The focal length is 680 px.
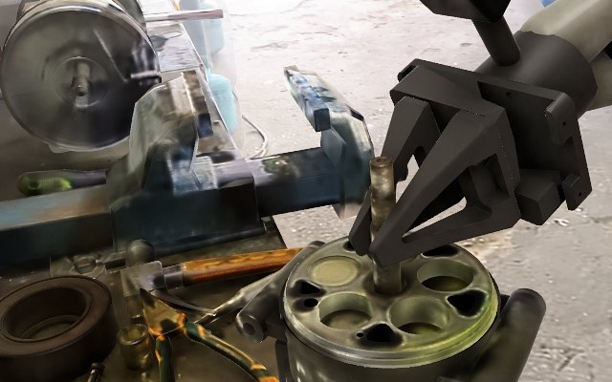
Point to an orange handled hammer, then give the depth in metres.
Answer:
(160, 281), 0.576 metres

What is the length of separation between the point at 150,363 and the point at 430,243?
0.29m

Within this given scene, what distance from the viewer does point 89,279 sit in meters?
0.58

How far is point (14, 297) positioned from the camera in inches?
22.31

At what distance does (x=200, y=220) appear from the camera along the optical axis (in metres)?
0.67

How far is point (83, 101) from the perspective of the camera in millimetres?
790

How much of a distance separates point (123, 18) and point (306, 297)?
544 millimetres

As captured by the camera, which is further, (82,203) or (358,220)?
(82,203)

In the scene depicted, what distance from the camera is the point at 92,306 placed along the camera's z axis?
0.55 metres

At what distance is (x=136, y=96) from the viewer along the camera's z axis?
2.650 ft

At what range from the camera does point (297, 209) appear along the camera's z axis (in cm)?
70.2

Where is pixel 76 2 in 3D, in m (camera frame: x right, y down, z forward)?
(-0.256, -0.210, 0.758)

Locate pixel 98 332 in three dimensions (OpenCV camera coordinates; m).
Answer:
(-0.160, 0.110, 0.527)

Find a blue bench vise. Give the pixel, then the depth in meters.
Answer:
(159,202), 0.648 meters

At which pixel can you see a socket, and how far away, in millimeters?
(137, 341), 510 millimeters

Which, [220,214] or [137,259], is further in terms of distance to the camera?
[220,214]

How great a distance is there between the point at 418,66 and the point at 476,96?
0.04 m

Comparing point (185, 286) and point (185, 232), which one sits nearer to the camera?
point (185, 286)

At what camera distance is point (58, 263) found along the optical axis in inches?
25.54

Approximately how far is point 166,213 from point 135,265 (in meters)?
0.07
